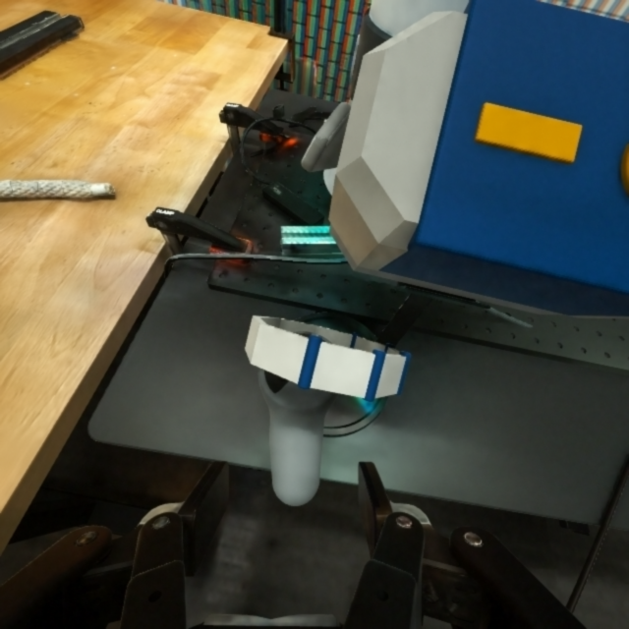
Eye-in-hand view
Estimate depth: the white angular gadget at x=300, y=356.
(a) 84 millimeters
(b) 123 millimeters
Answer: (b)
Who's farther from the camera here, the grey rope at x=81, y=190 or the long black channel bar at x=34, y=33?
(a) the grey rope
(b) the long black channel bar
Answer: (b)
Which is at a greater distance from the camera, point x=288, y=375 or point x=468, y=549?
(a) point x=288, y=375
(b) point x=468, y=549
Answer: (a)
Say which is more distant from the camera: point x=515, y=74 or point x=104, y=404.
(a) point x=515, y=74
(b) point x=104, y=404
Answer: (b)
